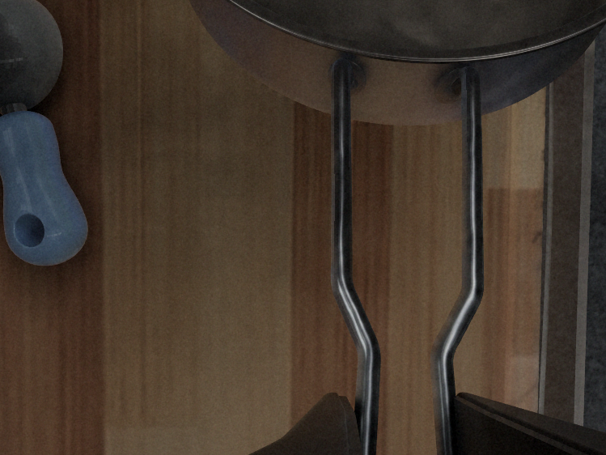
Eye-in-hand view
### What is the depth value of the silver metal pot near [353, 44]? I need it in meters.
Looks like 0.108 m.

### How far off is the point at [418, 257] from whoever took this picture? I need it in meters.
Estimated at 0.229 m.

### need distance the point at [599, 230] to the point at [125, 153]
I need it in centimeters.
Roughly 72.4 cm in a straight line.

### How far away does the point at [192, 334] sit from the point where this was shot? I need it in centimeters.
Somewhere near 23.1 cm.

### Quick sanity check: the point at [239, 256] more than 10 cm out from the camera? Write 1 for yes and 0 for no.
1

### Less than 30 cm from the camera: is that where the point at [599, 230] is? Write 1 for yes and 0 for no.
0

